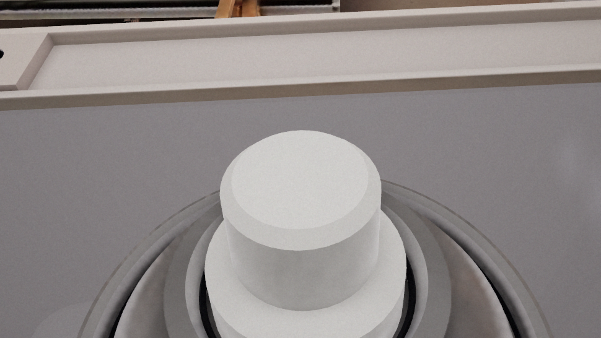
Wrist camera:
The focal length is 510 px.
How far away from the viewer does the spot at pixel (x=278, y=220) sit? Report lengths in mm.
41mm

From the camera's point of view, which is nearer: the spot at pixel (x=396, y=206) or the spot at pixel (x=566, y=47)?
the spot at pixel (x=396, y=206)

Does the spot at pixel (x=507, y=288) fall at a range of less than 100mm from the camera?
yes

